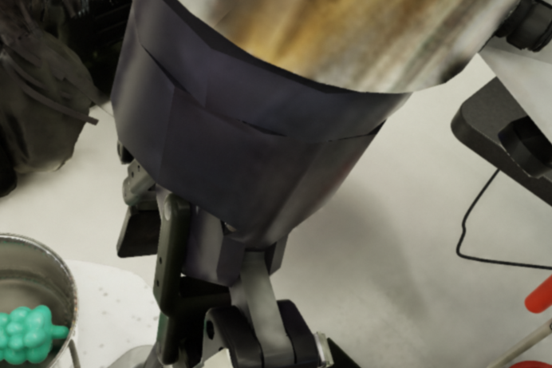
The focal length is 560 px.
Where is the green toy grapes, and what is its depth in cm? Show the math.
Location: (33, 339)
Opposite edges: (7, 313), (11, 363)
Span in pixels = √((11 − 7)² + (363 − 313)²) = 50 px
Actual span ≈ 3.6 cm
Distance = focal length × actual span ÷ span in pixels = 560 × 3.6 ÷ 50 = 40.3 cm
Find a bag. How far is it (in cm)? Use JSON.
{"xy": [50, 107], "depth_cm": 102.4}
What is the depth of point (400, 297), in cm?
114.5
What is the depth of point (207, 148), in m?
0.132
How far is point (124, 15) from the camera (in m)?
1.279
